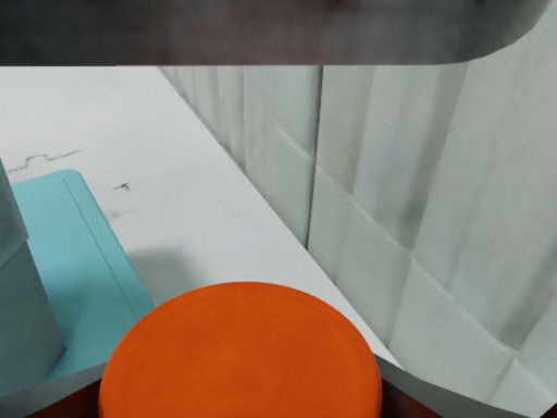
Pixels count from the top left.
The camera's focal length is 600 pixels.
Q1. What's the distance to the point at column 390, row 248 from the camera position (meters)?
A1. 0.40 m

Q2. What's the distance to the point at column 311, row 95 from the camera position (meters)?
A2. 0.43 m

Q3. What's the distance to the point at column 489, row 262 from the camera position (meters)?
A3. 0.31 m

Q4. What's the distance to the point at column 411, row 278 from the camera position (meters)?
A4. 0.38 m

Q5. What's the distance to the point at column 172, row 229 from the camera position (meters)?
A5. 0.53 m

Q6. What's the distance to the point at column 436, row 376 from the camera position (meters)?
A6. 0.39 m

